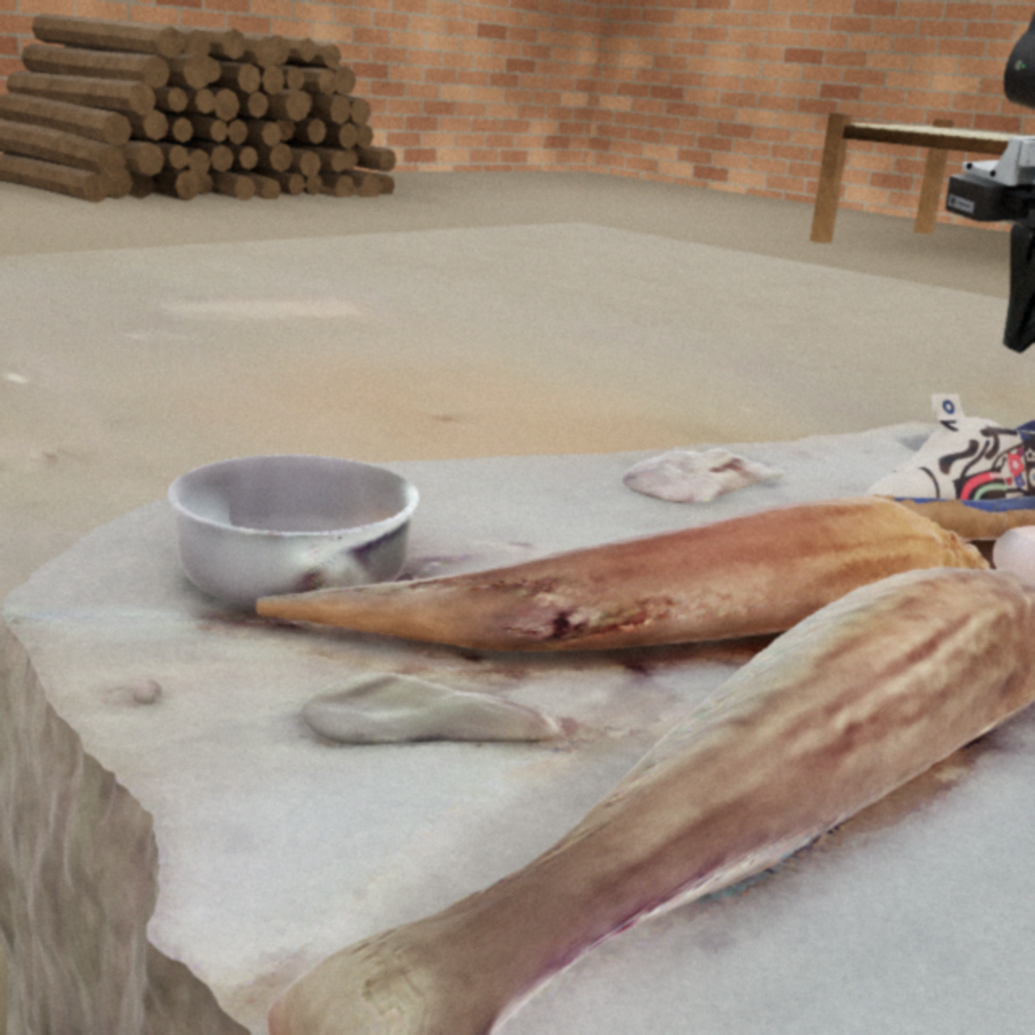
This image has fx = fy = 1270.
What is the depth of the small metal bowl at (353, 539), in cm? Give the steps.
Real size ≈ 13.2 cm
Opposite edges: (176, 543), (417, 504)
Size in pixels = √((417 − 176)² + (543 − 504)²) = 244 px
Depth = focal length × real size ÷ size in pixels = 1270 × 13.2 ÷ 244 = 68.7 cm
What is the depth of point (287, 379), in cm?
232.9
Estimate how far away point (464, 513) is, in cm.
85.3
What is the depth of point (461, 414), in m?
2.192
